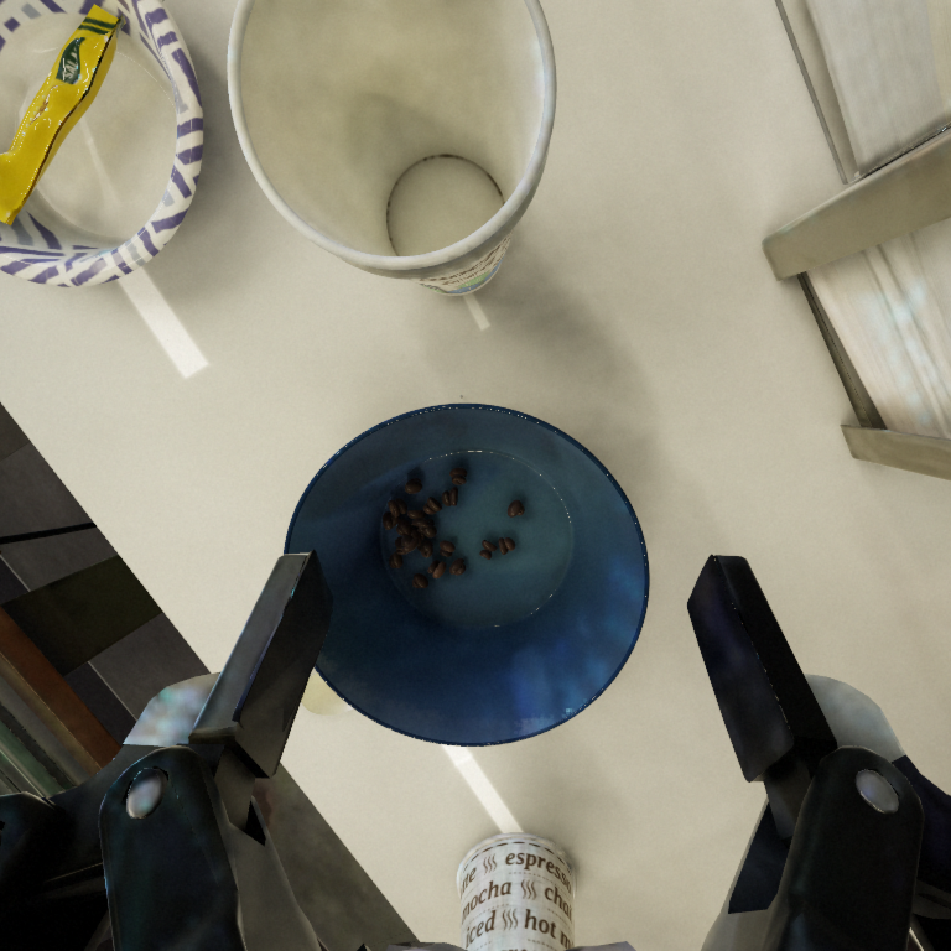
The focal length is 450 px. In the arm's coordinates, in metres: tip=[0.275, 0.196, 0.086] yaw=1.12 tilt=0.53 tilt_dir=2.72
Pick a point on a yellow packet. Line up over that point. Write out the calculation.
Yellow packet: at (8, 175)
Spot straight below the gripper: (512, 449)
Offset right in the image: about -0.239 m
Offset up in the image: about 0.130 m
Image right, in the arm's axes = (cos(yaw), sin(yaw)) = (cos(1.12), sin(1.12)) = (0.436, 0.900)
Image up, in the arm's axes = (-sin(yaw), cos(yaw)) = (-0.900, 0.436)
Move = offset right * image right + offset up * image up = -0.239 * (0.436, 0.900) + 0.130 * (-0.900, 0.436) = (-0.221, -0.158) m
Target = tip + move = (0.275, 0.196) + (-0.221, -0.158) = (0.054, 0.038) m
Length of the move = sqrt((-0.221)^2 + (-0.158)^2) = 0.272 m
Lined up before moving (within 0.02 m)? 0.272 >= 0.02, so no
